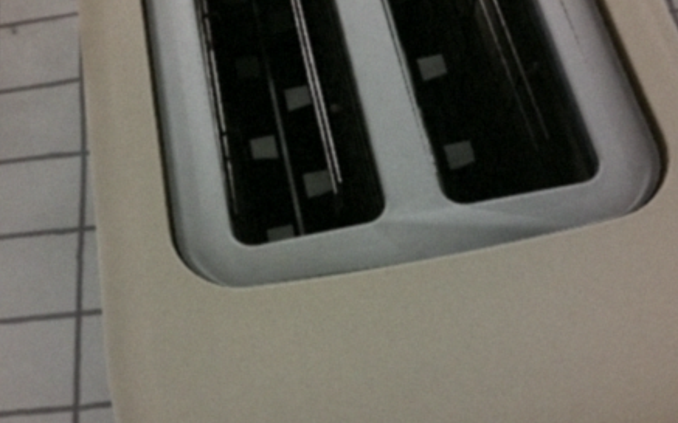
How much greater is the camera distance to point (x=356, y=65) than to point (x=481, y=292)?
Roughly 26 millimetres.

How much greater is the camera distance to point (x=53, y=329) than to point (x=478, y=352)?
Roughly 172 millimetres.

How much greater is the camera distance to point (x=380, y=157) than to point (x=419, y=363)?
Roughly 24 millimetres.

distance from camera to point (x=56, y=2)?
Roughly 355 millimetres.

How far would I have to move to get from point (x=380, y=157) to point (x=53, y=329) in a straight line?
Roughly 206 millimetres.

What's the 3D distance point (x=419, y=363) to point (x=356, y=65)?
Roughly 65 millimetres.

